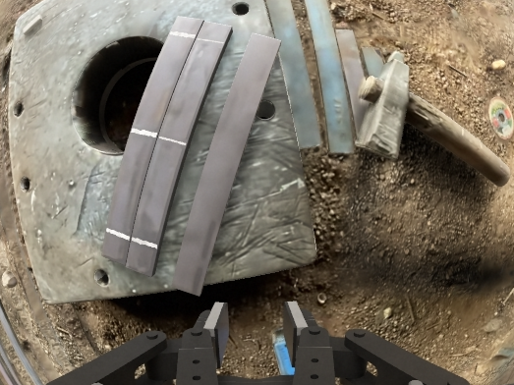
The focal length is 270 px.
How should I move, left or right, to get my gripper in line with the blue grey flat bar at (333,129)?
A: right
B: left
A: right
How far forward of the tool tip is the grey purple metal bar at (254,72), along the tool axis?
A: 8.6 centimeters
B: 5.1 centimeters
B: 5.1 centimeters
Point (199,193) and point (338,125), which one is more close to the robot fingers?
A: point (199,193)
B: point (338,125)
A: point (199,193)
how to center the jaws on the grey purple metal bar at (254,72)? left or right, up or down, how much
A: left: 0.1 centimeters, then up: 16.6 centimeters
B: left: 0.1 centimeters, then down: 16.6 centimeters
A: left: 0.1 centimeters, then up: 16.6 centimeters
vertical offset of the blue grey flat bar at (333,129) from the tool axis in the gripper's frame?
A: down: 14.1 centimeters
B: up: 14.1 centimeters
B: up: 14.1 centimeters
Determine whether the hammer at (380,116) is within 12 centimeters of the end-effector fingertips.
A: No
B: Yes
A: No
